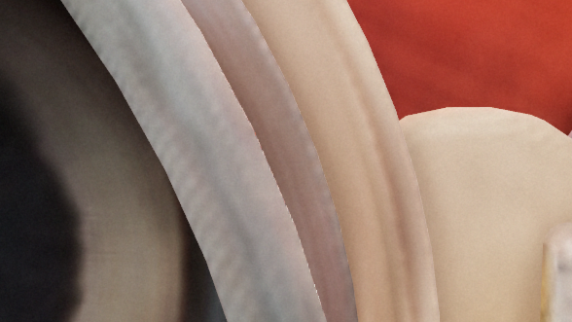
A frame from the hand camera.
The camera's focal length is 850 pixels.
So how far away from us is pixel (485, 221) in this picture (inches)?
About 5.8 in
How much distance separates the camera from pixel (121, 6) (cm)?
About 7.7 cm
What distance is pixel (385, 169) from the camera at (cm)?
About 14.1 cm
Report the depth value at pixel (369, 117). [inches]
About 5.5 in
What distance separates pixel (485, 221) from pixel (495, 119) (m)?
About 0.018 m
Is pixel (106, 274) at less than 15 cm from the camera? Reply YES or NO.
NO
